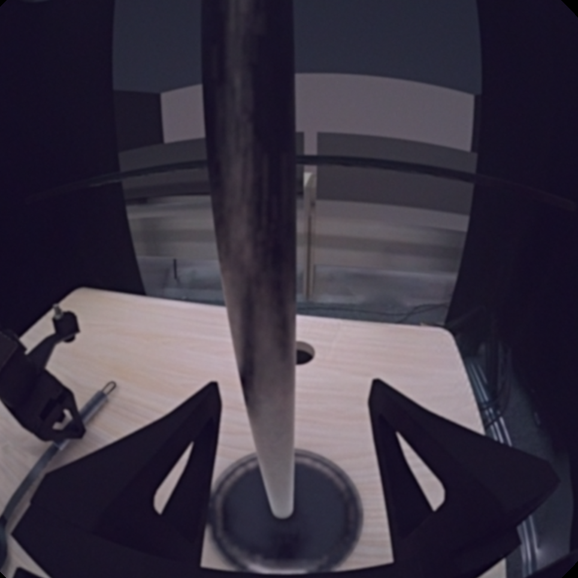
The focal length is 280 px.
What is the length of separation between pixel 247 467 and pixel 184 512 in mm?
188

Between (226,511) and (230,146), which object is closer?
(230,146)

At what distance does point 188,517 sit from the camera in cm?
6.5

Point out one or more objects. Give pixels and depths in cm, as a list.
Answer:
- long utensil [33,471]: 16.6 cm
- pole stand [283,498]: 13.7 cm

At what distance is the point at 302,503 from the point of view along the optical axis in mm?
187

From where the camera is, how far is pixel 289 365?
7.2 cm

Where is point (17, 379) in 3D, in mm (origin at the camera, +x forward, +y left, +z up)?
(156, 250, -84)

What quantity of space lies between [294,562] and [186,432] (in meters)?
0.20

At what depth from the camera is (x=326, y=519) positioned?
17.5cm

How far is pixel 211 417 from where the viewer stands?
9.0cm

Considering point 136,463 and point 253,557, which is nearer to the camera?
point 136,463

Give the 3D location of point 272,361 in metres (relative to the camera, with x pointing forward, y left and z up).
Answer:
(0.067, 0.004, -0.018)

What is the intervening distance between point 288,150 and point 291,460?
12.0 centimetres

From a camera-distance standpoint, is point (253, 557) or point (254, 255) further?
point (253, 557)

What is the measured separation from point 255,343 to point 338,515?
0.731 ft

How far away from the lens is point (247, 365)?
0.07m

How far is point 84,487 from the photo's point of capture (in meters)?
0.03

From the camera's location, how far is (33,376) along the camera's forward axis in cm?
17.9
